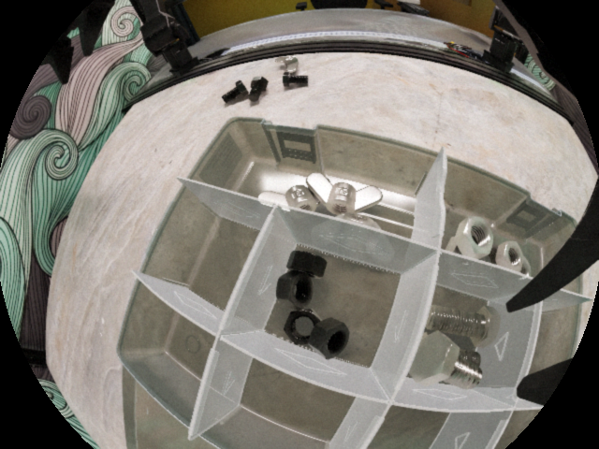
Query: Can you tell me which is farther away, the silver nut at 484,237 or the silver screw at 461,371? Reply in plain English.
Result: The silver nut, I'd say.
Query: Straight-line distance, the black nut at 289,281 to the silver screw at 461,371 in metres? Reply in plain English.
Result: approx 0.105 meters
Query: Depth estimate for the point at 293,32, please. Give it in metres. Reply in plain English.
Result: 0.342 meters or so.
Query: What's the range from the camera to the point at 427,28 in metres? Reply in plain English.
Result: The depth is 0.304 meters.
Query: What is the depth value of the black fastener at 325,338 in metres? Reply in plain English.
Result: That's 0.095 meters.
Query: How far does the point at 182,29 lie from the point of view of this shot in metres? Reply in plain English.
Result: Estimated at 0.266 meters.
Query: From the camera's point of view, is the black nut at 289,281 more than 0.052 meters away? (Y/N)
Result: Y
